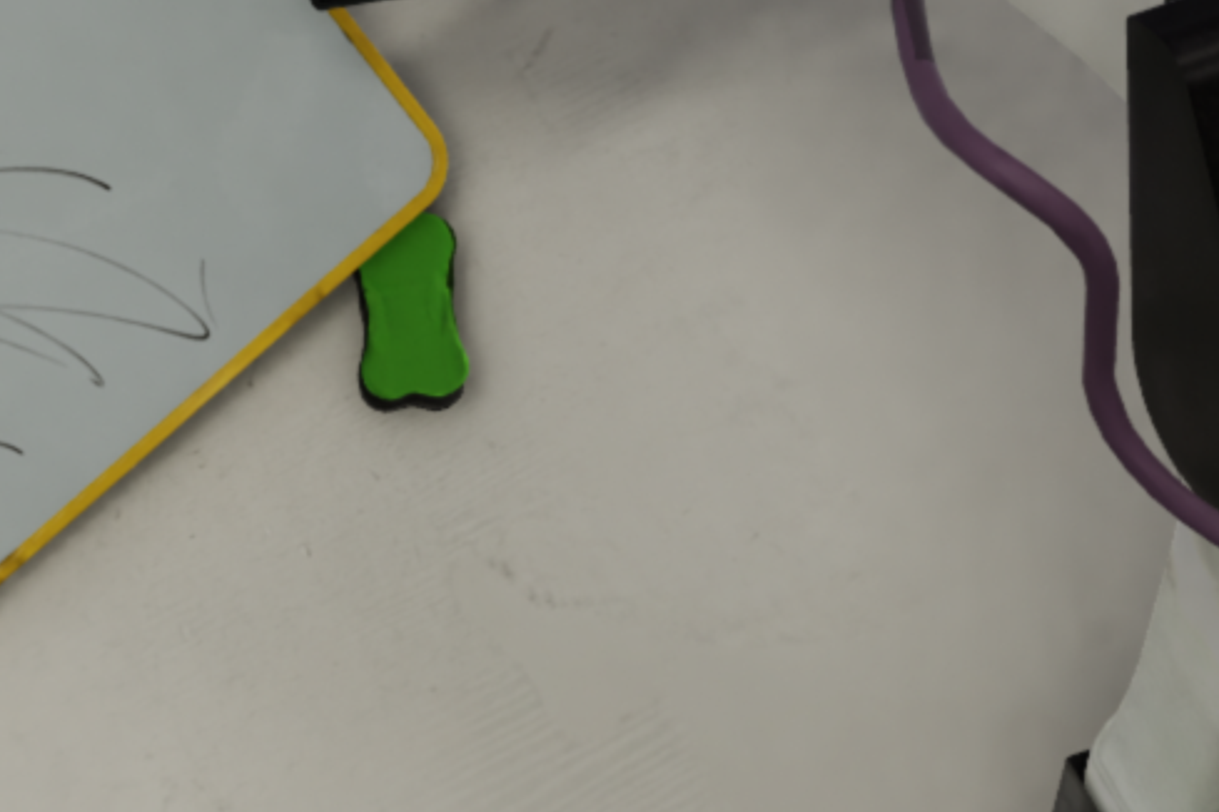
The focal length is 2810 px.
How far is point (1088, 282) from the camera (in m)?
0.605
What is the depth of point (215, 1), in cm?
103.6
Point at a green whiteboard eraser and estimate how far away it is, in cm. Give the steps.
Location: (400, 369)
Edges: (405, 226), (414, 405)
Apparent span = √((414 − 405)² + (405 − 226)²) = 179 px
Actual span ≈ 6.9 cm
Depth = focal length × actual span / apparent span = 2810 × 6.9 / 179 = 108.3 cm
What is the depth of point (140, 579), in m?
1.039
